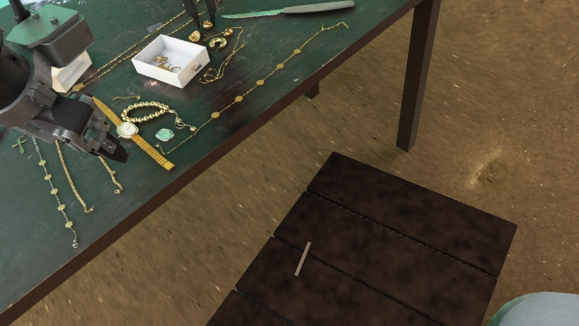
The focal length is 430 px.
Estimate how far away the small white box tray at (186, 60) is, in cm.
63.4
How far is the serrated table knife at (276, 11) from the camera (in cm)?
67.9
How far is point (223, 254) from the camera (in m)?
1.19
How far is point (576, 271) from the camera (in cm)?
106.7
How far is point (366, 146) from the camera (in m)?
1.39
